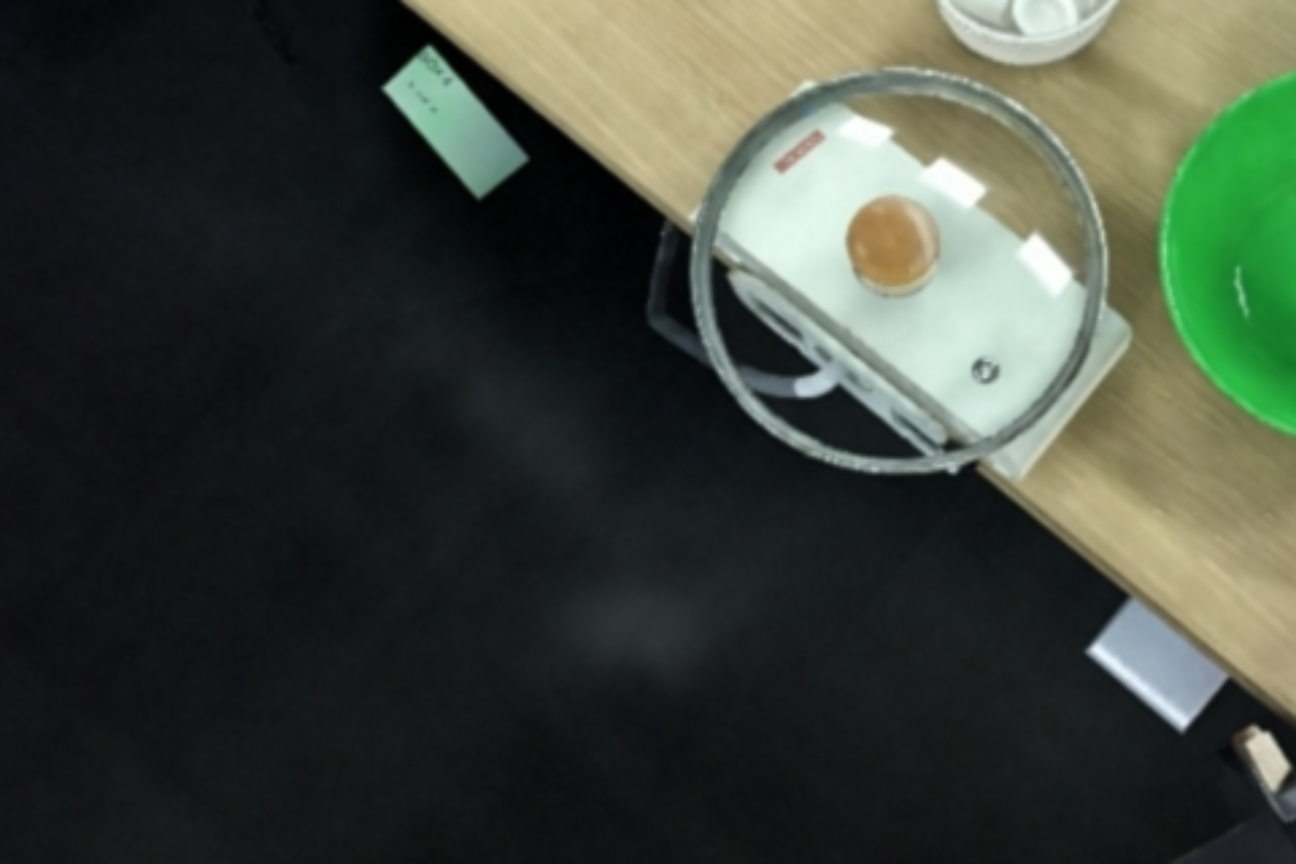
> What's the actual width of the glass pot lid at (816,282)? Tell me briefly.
Around 6.6 in across.
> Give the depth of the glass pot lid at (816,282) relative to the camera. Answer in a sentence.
I'd say 36.1 in.
